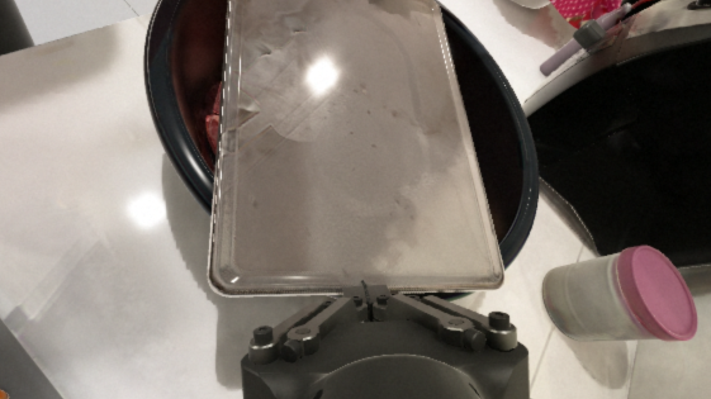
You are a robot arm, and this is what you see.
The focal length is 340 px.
How far off is the metal scale pan near (326,58) from whoever took this picture?
Answer:
about 0.285 metres
Does the jar near (598,307) lie beyond 0.3 metres of the camera? Write 1 for yes and 0 for no.
Answer:
1
The point at (659,308) nearer to the lens than the point at (695,247)? Write 1 for yes and 0 for no.
Answer:
1
I want to know how far the point at (256,257) is from the camera.
Answer:
about 0.200 metres
Straight-line distance, the metal scale pan near (326,58) to the jar near (598,307)?
Answer:
about 0.403 metres
Measure the point at (307,226) to the point at (37,370), straight line.
Answer:
about 0.199 metres
What is the distance between the camera and the point at (307,226)?
Answer:
about 0.222 metres
